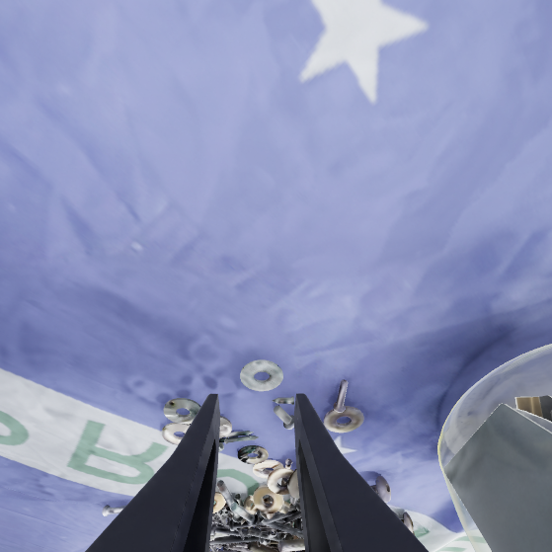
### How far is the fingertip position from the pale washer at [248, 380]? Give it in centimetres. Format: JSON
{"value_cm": 1.4}

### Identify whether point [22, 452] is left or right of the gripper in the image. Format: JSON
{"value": "left"}

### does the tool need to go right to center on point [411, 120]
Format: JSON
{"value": true}

